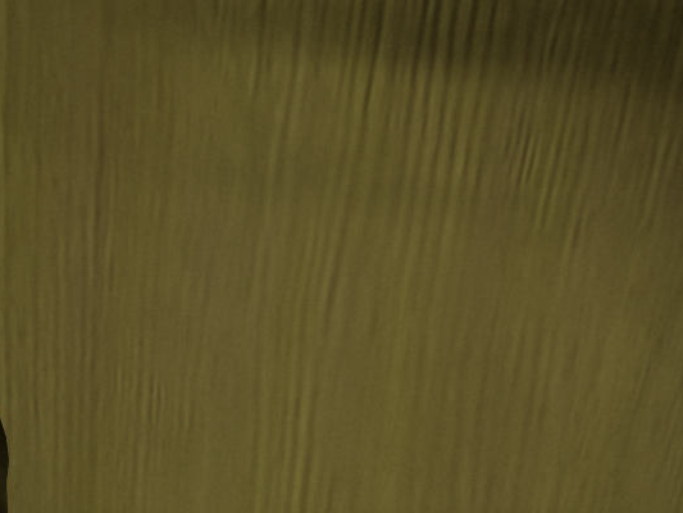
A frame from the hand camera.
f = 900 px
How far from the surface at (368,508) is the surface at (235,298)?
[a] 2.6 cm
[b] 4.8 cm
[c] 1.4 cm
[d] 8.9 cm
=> d
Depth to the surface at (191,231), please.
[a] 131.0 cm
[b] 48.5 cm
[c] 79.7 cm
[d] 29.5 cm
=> d
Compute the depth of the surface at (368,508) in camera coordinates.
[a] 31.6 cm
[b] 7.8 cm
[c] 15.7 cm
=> a
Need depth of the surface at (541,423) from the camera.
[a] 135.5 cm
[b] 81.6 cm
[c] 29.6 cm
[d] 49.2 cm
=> c
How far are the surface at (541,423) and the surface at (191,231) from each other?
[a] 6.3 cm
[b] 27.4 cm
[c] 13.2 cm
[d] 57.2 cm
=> c
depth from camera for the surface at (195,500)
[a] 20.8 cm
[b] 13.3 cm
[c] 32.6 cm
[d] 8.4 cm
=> c
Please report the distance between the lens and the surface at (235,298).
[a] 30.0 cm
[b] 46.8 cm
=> a
